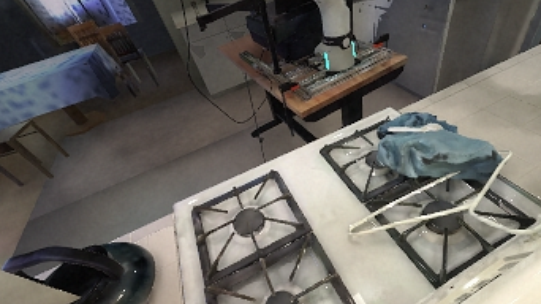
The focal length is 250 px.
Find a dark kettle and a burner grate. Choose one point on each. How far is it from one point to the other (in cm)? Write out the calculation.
Dark kettle: pixel (130, 258), depth ≈ 54.3 cm
Burner grate: pixel (301, 228), depth ≈ 58.4 cm
Offset in the image plane ≈ 37.5 cm
Depth offset = 58.4 − 54.3 = 4.1 cm
Straight-line distance = √(offset in the image plane² + depth offset²) = √(37.5² + 4.1²) = 37.7 cm
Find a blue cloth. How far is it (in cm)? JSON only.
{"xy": [408, 160], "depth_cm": 58.5}
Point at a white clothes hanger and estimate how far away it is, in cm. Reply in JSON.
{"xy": [464, 206], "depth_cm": 44.7}
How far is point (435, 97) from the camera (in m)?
0.849
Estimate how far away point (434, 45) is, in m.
1.918
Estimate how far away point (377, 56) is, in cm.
116.5
